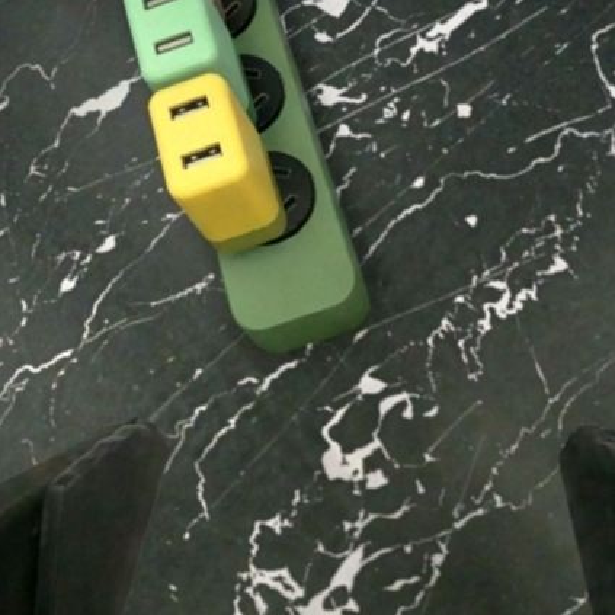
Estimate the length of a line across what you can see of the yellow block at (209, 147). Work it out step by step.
Actual size: about 5.7 cm
Endpoints: (187, 80), (243, 249)
Apparent size = sqrt((243 - 187)^2 + (249 - 80)^2) = 178 px
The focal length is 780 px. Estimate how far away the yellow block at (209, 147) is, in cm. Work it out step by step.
Distance from the camera = focal length * actual size / apparent size = 780 * 5.7 / 178 = 25.0 cm
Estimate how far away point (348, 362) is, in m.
0.287
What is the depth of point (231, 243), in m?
0.261
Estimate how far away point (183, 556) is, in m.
0.274
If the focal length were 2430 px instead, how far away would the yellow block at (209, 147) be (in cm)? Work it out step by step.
Distance from the camera = focal length * actual size / apparent size = 2430 * 5.7 / 178 = 77.8 cm
